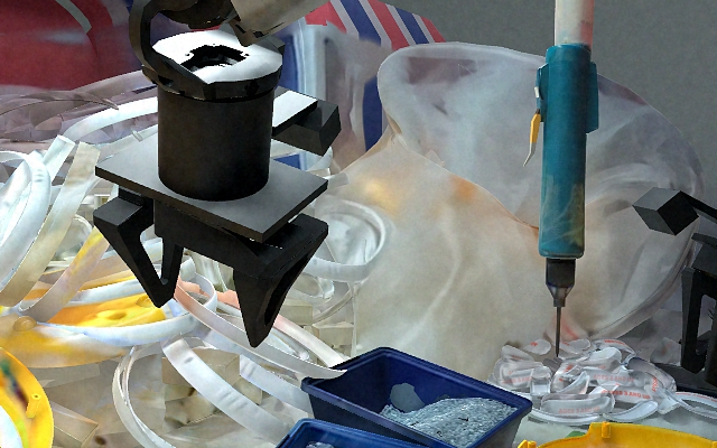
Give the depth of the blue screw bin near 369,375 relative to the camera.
0.767 m.
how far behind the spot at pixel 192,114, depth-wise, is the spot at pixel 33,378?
0.185 m.
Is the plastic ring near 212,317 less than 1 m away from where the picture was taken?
Yes.
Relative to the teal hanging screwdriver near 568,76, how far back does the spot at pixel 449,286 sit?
0.292 m.
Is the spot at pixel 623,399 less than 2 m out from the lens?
Yes.
